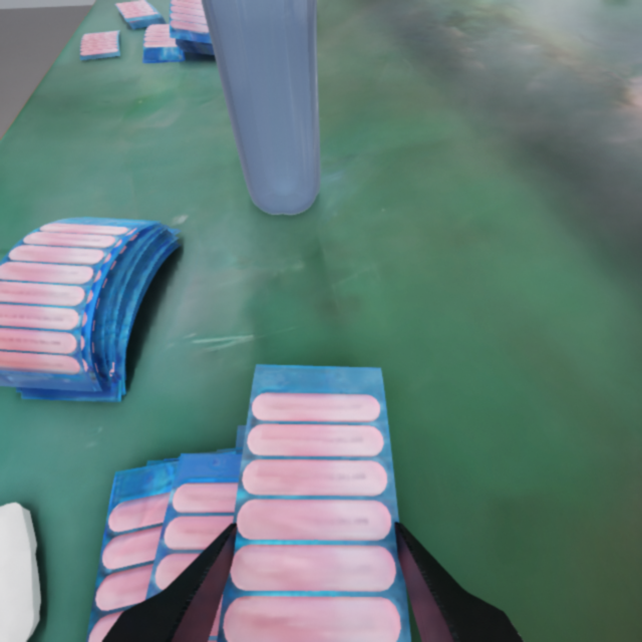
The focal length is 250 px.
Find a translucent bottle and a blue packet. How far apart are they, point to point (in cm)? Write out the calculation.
Translucent bottle: pixel (246, 41), depth ≈ 11.9 cm
Blue packet: pixel (97, 50), depth ≈ 36.7 cm
Gap across the image ≈ 40.0 cm
Depth gap = 36.7 − 11.9 = 24.8 cm
Distance = √(gap across the image² + depth gap²) = √(40.0² + 24.8²) = 47.1 cm
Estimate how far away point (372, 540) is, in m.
0.08
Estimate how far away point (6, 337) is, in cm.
12.2
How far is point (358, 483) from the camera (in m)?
0.09
